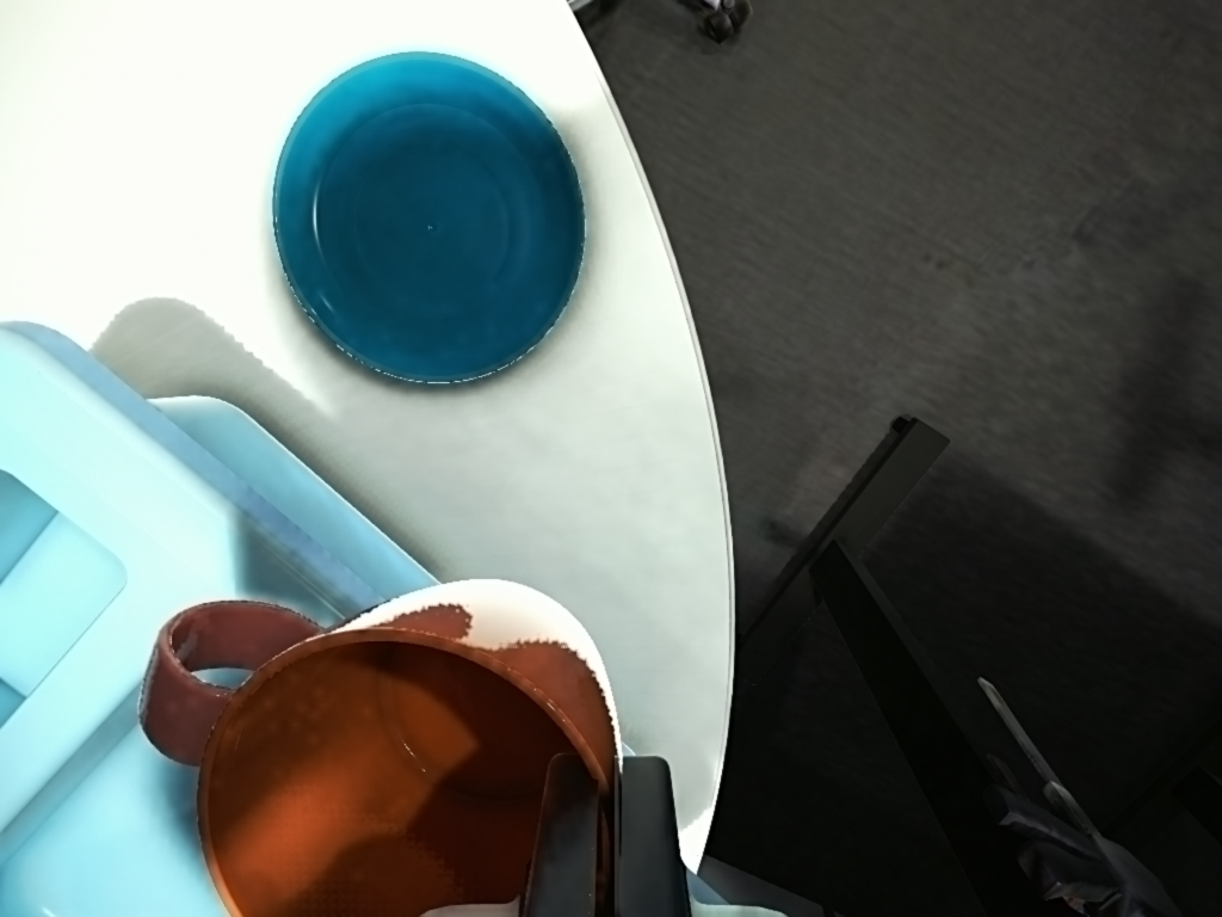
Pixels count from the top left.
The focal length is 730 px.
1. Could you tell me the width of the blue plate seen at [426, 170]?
0.099 m.
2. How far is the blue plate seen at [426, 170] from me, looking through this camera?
0.230 m.
